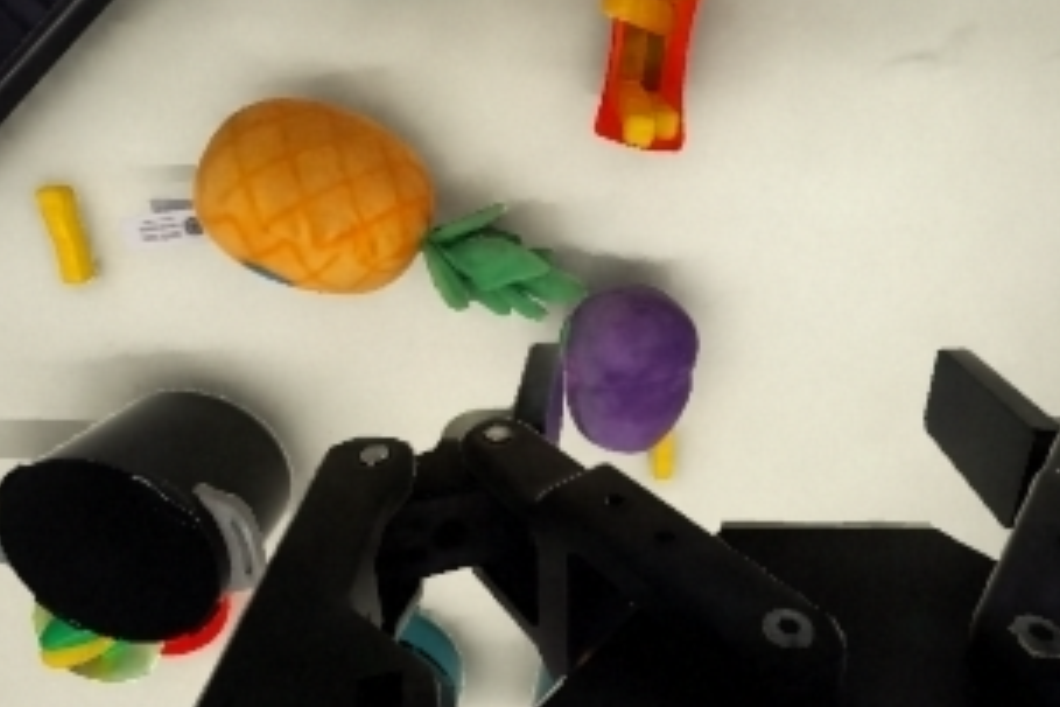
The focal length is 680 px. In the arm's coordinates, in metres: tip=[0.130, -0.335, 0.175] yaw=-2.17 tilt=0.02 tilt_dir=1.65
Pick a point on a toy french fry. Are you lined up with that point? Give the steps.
Toy french fry: pixel (659, 15)
Going straight down, the gripper lands at: (678, 191)
Gap right in the picture ≈ -0.016 m
Gap up in the picture ≈ 0.081 m
Picture right, in the arm's axes = (cos(yaw), sin(yaw)) = (cos(-2.17), sin(-2.17)) = (-0.564, -0.826)
Picture up, in the arm's axes = (-sin(yaw), cos(yaw)) = (0.826, -0.564)
Move = gap right × picture right + gap up × picture up = -0.016 × (-0.564, -0.826) + 0.081 × (0.826, -0.564) = (0.076, -0.032) m
Goal = tip + move = (0.130, -0.335) + (0.076, -0.032) = (0.206, -0.367) m
Distance to move = √(0.076² + (-0.032)²) = 0.082 m
Lined up (within 0.02 m)? 0.082 ≥ 0.02, so no
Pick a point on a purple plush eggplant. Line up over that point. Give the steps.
Purple plush eggplant: pixel (631, 400)
Going straight down, the gripper lands at: (678, 191)
Gap right in the picture ≈ -0.022 m
Gap up in the picture ≈ -0.087 m
Picture right, in the arm's axes = (cos(yaw), sin(yaw)) = (cos(-2.17), sin(-2.17)) = (-0.564, -0.826)
Picture up, in the arm's axes = (-sin(yaw), cos(yaw)) = (0.826, -0.564)
Move = gap right × picture right + gap up × picture up = -0.022 × (-0.564, -0.826) + (-0.087) × (0.826, -0.564) = (-0.059, 0.067) m
Goal = tip + move = (0.130, -0.335) + (-0.059, 0.067) = (0.071, -0.268) m
Distance to move = √((-0.059)² + 0.067²) = 0.089 m
Lined up before moving (within 0.02 m)? 0.089 ≥ 0.02, so no
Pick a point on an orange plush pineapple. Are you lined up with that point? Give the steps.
Orange plush pineapple: pixel (344, 173)
Going straight down, the gripper lands at: (678, 191)
Gap right in the picture ≈ -0.143 m
Gap up in the picture ≈ 0.019 m
Picture right, in the arm's axes = (cos(yaw), sin(yaw)) = (cos(-2.17), sin(-2.17)) = (-0.564, -0.826)
Picture up, in the arm's axes = (-sin(yaw), cos(yaw)) = (0.826, -0.564)
Move = gap right × picture right + gap up × picture up = -0.143 × (-0.564, -0.826) + 0.019 × (0.826, -0.564) = (0.096, 0.107) m
Goal = tip + move = (0.130, -0.335) + (0.096, 0.107) = (0.226, -0.228) m
Distance to move = √(0.096² + 0.107²) = 0.144 m
Lined up (within 0.02 m)? 0.144 ≥ 0.02, so no
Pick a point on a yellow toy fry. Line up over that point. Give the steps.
Yellow toy fry: pixel (64, 201)
Going straight down, the gripper lands at: (678, 191)
Gap right in the picture ≈ -0.311 m
Gap up in the picture ≈ -0.011 m
Picture right, in the arm's axes = (cos(yaw), sin(yaw)) = (cos(-2.17), sin(-2.17)) = (-0.564, -0.826)
Picture up, in the arm's axes = (-sin(yaw), cos(yaw)) = (0.826, -0.564)
Move = gap right × picture right + gap up × picture up = -0.311 × (-0.564, -0.826) + (-0.011) × (0.826, -0.564) = (0.166, 0.263) m
Goal = tip + move = (0.130, -0.335) + (0.166, 0.263) = (0.296, -0.072) m
Distance to move = √(0.166² + 0.263²) = 0.311 m
Lined up before moving (within 0.02 m)? 0.311 ≥ 0.02, so no
